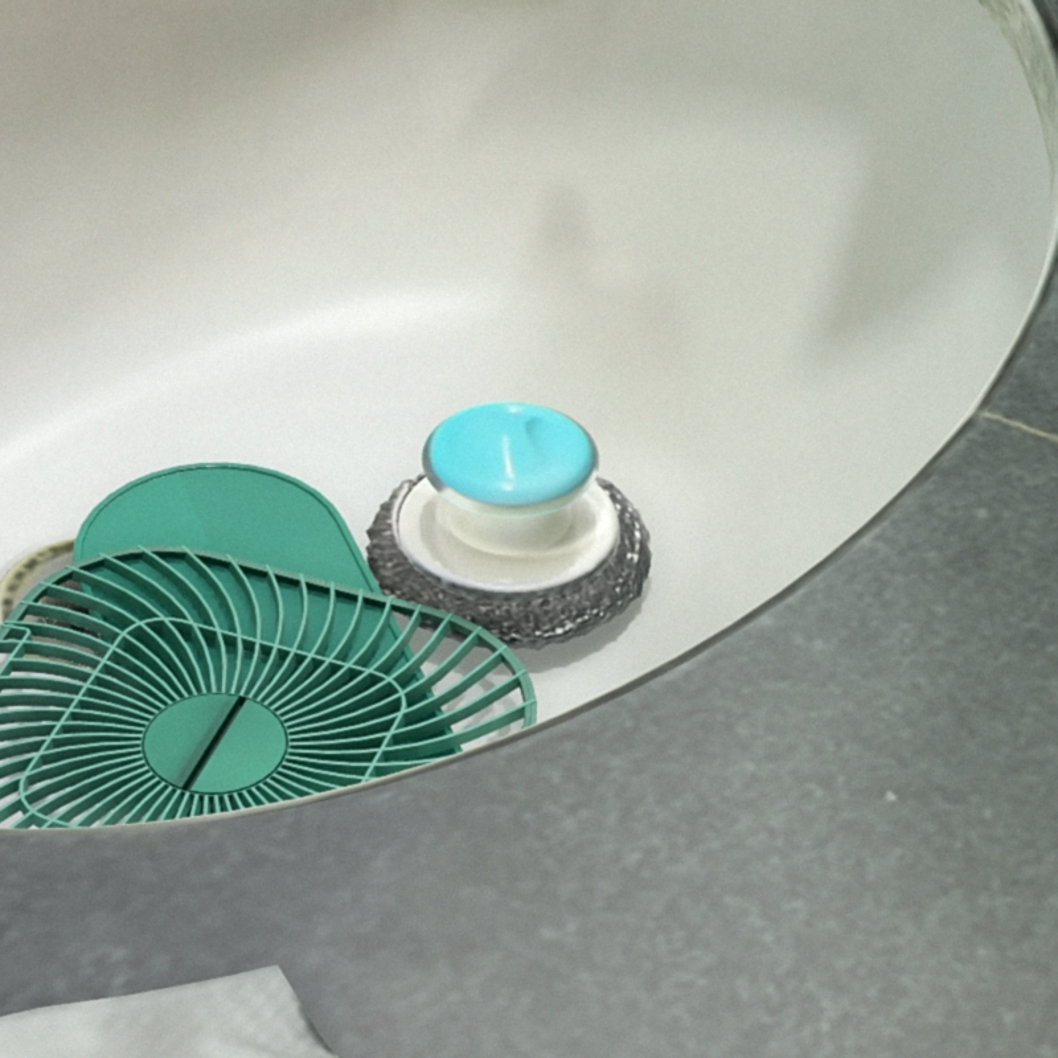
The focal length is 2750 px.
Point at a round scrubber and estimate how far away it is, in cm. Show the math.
Pixel: (478, 552)
Edges: (414, 478), (647, 577)
Span in pixels = sqrt((647 - 414)**2 + (577 - 478)**2) = 253 px
True span ~ 8.1 cm
Depth = focal length * true span / span in pixels = 2750 * 8.1 / 253 = 88.0 cm
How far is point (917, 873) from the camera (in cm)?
52.3
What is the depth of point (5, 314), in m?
0.928
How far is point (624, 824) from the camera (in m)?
0.533
